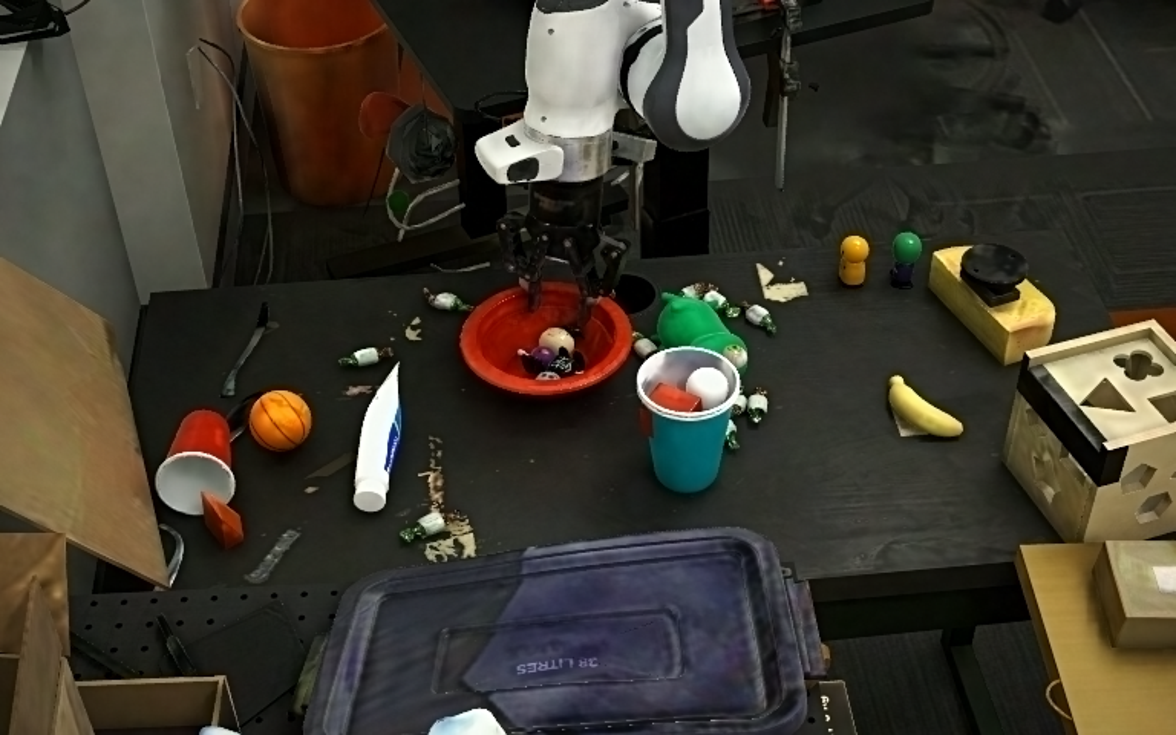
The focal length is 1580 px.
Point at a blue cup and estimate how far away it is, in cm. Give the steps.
Position in the image: (686, 440)
Edges: (688, 347), (688, 492)
Apparent size = 492 - 347 = 145 px
True size ≈ 14.0 cm
Depth = focal length × true size / apparent size = 1580 × 14.0 / 145 = 152.6 cm
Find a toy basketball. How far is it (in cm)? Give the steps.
Position in the image: (268, 415)
Edges: (249, 421), (310, 421)
Apparent size = 310 - 249 = 61 px
True size ≈ 5.9 cm
Depth = focal length × true size / apparent size = 1580 × 5.9 / 61 = 152.8 cm
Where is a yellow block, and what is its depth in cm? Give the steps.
Position in the image: (979, 288)
Edges: (963, 324), (1027, 262)
Apparent size = √((1027 - 963)² + (324 - 262)²) = 89 px
True size ≈ 9.7 cm
Depth = focal length × true size / apparent size = 1580 × 9.7 / 89 = 172.2 cm
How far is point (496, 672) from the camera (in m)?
1.20
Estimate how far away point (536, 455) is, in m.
1.57
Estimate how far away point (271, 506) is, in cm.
152.6
